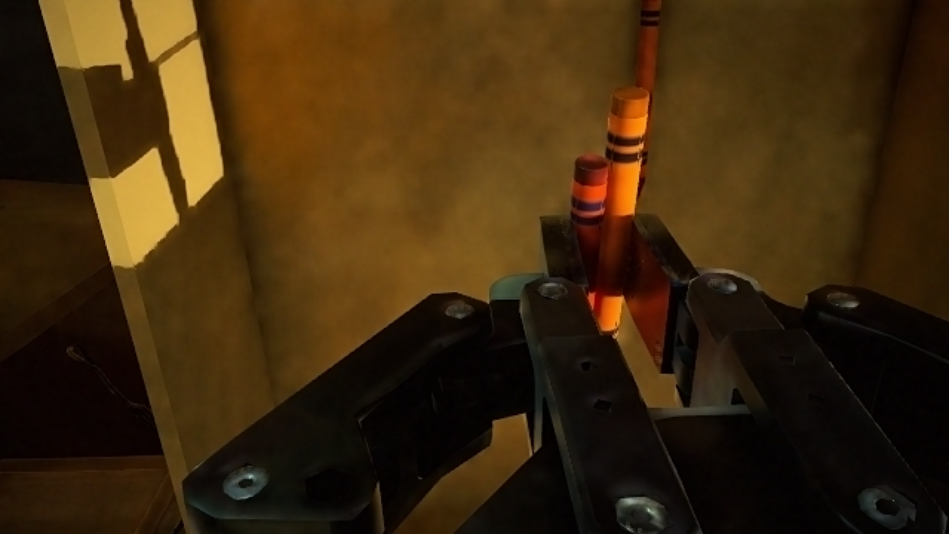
Can you see if the surface at <656, 384> is left of the fingertips? (Y/N)
N

Camera-to-surface at <911, 126> range? Tell me briefly.
About 31cm.

How far should the end effector advance along its axis to be level with the surface at <869, 236>? Tell me briefly.
Something like 16cm.

